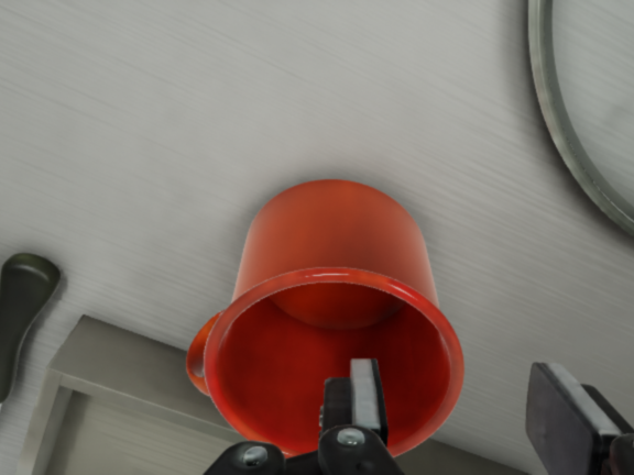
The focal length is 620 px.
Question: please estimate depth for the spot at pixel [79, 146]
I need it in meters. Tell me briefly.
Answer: 0.259 m.

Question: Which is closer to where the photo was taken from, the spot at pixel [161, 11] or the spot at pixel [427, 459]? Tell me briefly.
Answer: The spot at pixel [161, 11], it seems.

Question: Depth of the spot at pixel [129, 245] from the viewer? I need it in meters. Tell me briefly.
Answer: It's about 0.283 m away.

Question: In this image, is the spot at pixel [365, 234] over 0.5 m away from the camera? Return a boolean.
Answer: false

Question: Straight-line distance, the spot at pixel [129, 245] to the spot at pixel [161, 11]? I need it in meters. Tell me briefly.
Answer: Around 0.107 m.

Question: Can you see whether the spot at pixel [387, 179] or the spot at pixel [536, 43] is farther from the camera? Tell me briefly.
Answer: It would be the spot at pixel [387, 179].

